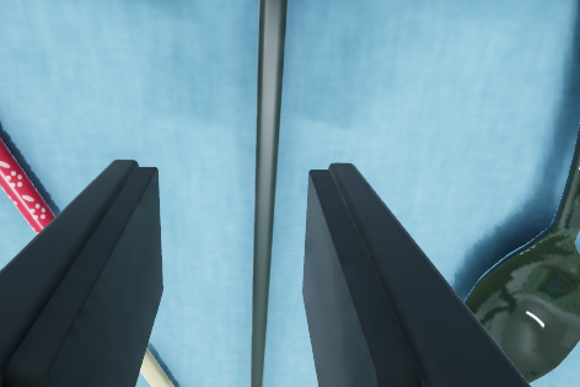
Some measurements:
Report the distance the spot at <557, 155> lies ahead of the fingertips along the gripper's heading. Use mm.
38 millimetres more.

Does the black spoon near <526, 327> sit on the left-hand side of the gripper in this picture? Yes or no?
No.

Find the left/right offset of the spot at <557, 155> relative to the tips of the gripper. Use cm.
Approximately 8 centimetres right.

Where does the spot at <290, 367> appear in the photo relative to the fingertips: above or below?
In the photo, the spot at <290, 367> is below the fingertips.

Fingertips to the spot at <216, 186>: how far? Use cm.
The gap is 4 centimetres.

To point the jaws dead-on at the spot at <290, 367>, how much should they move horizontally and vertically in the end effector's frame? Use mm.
It's 15 millimetres right and 75 millimetres down.

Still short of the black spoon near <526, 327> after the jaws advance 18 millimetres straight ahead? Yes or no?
Yes.

